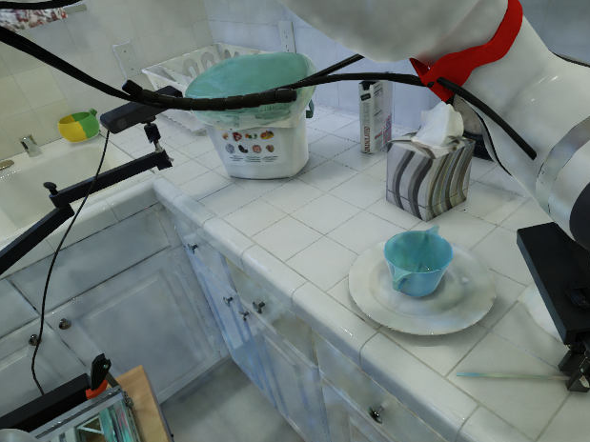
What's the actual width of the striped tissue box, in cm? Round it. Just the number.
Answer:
16
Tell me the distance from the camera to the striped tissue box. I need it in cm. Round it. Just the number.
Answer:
66
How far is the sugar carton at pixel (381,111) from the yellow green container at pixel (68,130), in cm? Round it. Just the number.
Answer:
104
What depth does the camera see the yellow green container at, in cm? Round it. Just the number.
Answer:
127
